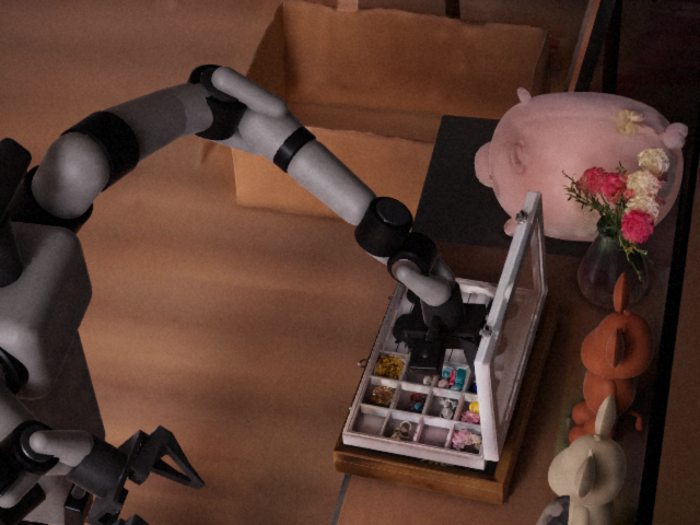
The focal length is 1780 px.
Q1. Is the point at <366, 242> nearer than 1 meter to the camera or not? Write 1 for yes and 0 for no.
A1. 0

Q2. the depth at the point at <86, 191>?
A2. around 2.18 meters

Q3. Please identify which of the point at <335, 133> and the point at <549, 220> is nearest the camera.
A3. the point at <549, 220>

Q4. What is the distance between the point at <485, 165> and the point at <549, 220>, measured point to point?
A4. around 0.15 meters

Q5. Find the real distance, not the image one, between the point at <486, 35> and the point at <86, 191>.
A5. around 1.87 meters

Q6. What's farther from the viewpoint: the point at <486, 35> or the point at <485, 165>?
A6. the point at <486, 35>

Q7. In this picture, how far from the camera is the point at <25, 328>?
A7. around 2.08 meters

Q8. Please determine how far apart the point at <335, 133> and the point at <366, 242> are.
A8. around 1.34 meters

